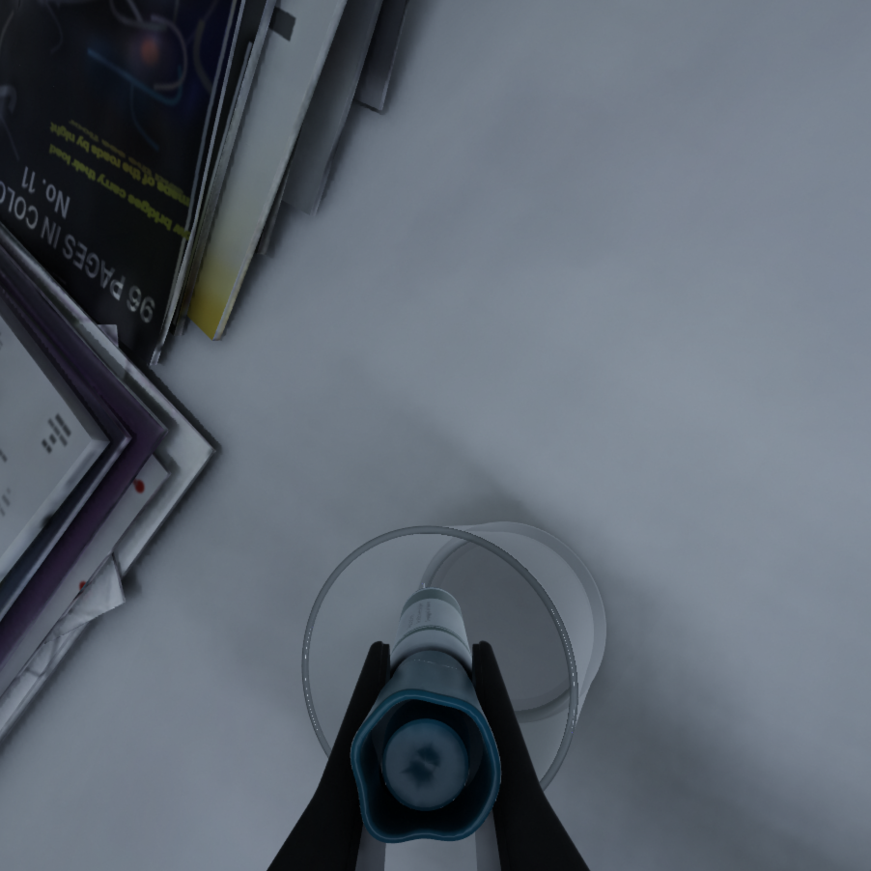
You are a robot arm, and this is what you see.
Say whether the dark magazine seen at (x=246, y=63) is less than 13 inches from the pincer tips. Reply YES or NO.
YES

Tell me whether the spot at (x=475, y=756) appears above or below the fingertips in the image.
below

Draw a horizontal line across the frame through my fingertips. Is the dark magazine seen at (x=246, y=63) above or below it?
above

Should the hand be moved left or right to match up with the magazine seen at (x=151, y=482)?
left

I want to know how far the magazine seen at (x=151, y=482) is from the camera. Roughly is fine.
roughly 12 inches

